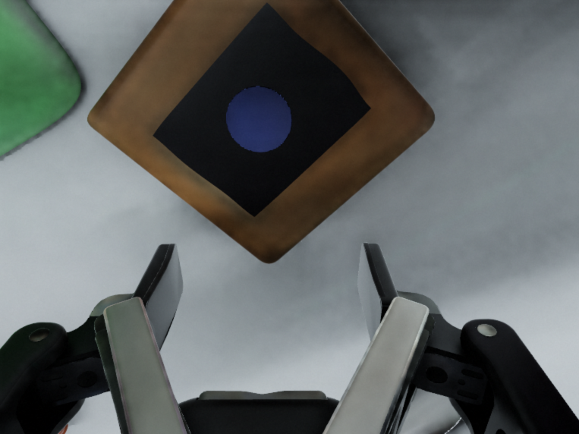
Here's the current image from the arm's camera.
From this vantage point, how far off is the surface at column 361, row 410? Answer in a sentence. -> Looking through the camera, the surface at column 361, row 410 is about 85 millimeters away.
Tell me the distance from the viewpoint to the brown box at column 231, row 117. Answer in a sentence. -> From the lens, the brown box at column 231, row 117 is about 143 millimeters away.
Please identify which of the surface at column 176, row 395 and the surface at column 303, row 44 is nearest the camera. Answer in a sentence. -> Of the surface at column 176, row 395 and the surface at column 303, row 44, the shallower in depth is the surface at column 303, row 44.
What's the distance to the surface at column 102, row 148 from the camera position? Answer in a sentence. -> The camera sees the surface at column 102, row 148 at a depth of 192 millimeters.
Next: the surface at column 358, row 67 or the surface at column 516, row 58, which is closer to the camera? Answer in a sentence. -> Looking at the surface at column 358, row 67 and the surface at column 516, row 58, what sits nearer the lens is the surface at column 358, row 67.
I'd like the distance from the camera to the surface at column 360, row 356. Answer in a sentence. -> The range from the camera to the surface at column 360, row 356 is 251 millimeters.
